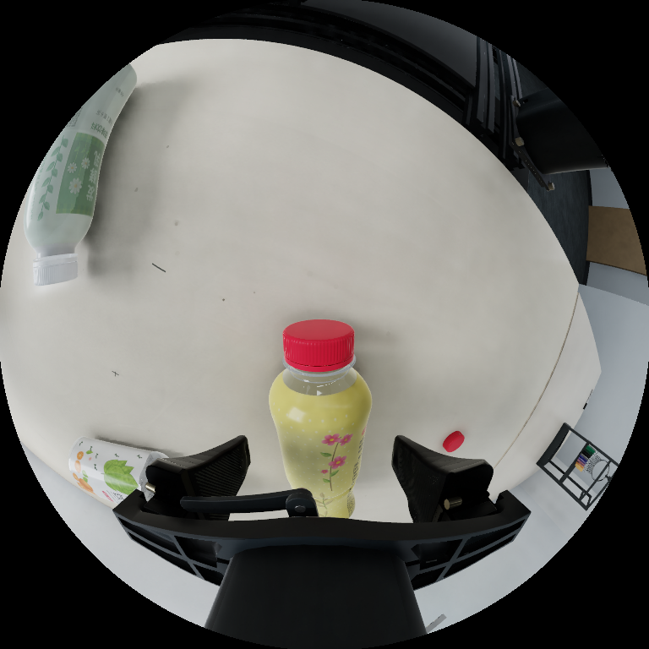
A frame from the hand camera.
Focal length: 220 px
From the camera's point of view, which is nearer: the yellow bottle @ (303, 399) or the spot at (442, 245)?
In the comparison between the yellow bottle @ (303, 399) and the spot at (442, 245), the closer to the camera is the yellow bottle @ (303, 399).
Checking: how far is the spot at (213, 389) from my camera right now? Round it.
The estimated depth of the spot at (213, 389) from the camera is 15 cm.
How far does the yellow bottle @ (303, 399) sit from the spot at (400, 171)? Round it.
The vector from the spot at (400, 171) to the yellow bottle @ (303, 399) has a length of 17 cm.
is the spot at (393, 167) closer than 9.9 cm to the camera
No
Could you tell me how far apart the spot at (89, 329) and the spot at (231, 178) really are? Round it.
In the real scene, the spot at (89, 329) and the spot at (231, 178) are separated by 17 cm, point to point.
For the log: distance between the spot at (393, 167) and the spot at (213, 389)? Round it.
Measured point to point, the spot at (393, 167) and the spot at (213, 389) are 21 cm apart.
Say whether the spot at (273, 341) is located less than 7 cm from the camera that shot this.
No
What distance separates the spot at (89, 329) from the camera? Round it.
The distance from the camera to the spot at (89, 329) is 12 cm.
